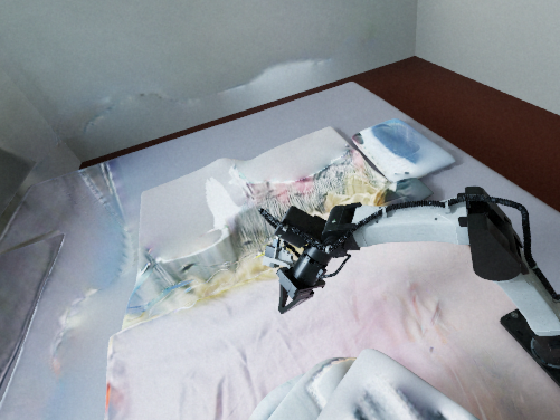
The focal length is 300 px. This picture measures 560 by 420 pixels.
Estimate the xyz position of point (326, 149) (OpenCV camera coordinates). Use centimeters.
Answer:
(22.6, -28.5, 139.4)

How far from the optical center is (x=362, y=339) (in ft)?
2.41

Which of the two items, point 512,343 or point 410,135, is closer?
point 512,343

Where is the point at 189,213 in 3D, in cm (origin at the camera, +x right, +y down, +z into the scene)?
(-35.7, 1.4, 130.9)

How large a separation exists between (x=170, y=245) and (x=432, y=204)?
98.6cm

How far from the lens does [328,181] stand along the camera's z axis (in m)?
1.21

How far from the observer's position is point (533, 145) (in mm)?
1582

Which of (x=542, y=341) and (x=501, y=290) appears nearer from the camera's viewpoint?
(x=542, y=341)

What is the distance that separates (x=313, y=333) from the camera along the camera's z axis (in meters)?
0.78

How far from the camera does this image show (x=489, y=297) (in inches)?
28.04

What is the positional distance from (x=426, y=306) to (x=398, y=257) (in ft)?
0.54

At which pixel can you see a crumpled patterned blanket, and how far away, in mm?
[169, 304], 974 mm

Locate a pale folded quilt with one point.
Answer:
[300, 402]

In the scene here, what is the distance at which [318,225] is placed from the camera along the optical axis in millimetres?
581

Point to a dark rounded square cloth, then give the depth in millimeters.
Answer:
(415, 193), 1028 millimeters

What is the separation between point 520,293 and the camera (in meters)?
0.46

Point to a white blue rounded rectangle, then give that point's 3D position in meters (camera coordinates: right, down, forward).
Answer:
[399, 144], at (0.523, -0.284, 1.252)

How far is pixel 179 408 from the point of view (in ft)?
2.45

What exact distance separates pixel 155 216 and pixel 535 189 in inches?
70.93

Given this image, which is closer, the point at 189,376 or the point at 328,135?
the point at 189,376

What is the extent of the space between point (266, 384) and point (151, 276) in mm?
581
